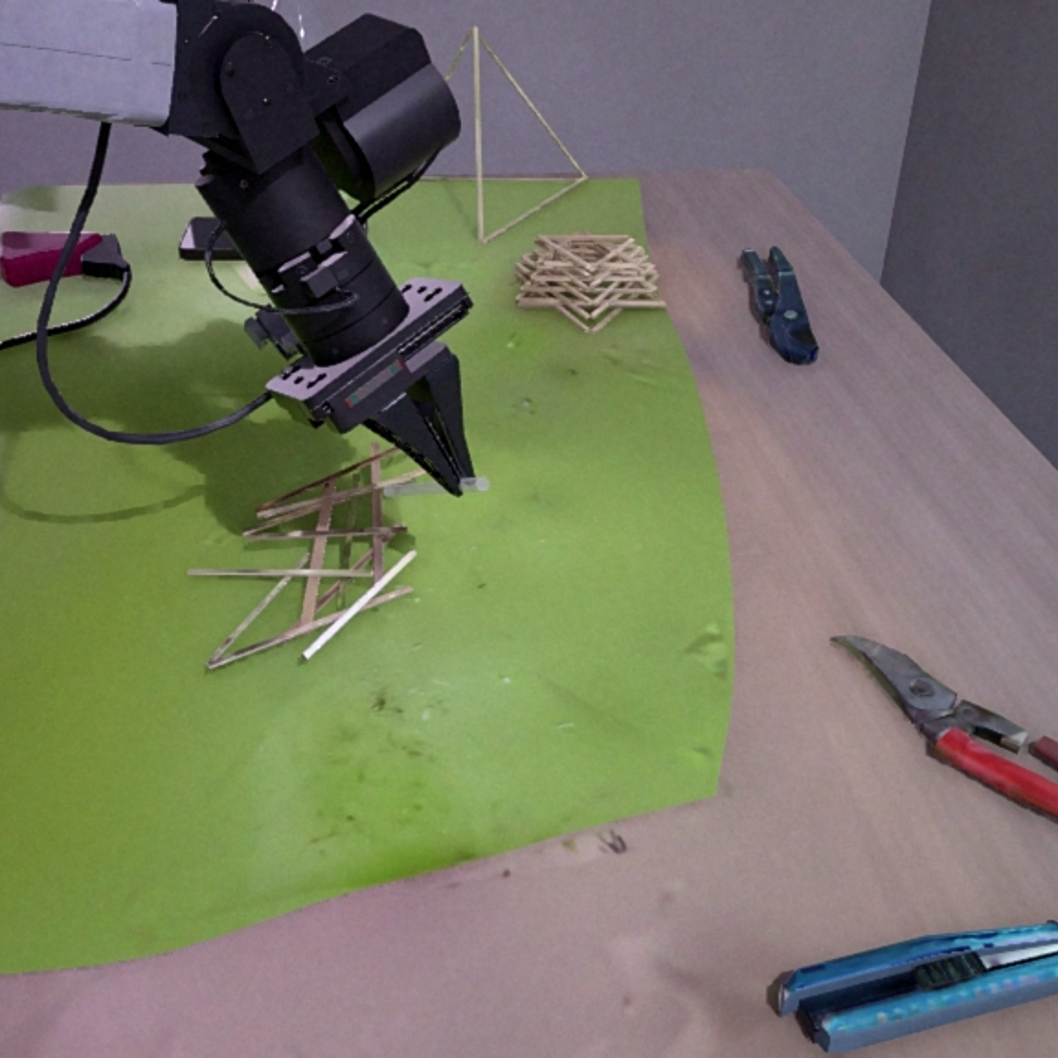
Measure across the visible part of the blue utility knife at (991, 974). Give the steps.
Actual size ~ 3.4 cm
Edge pixels: (980, 929), (1001, 1009)
Apparent size = sqrt((1001 - 980)**2 + (1009 - 929)**2) = 83 px
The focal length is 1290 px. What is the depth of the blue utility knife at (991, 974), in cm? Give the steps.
Distance from the camera = focal length * actual size / apparent size = 1290 * 3.4 / 83 = 52.8 cm
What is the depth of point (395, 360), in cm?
63.8
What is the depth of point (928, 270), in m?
2.419
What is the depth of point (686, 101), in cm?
238.5
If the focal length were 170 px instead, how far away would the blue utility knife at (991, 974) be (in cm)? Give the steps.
Distance from the camera = focal length * actual size / apparent size = 170 * 3.4 / 83 = 7.0 cm
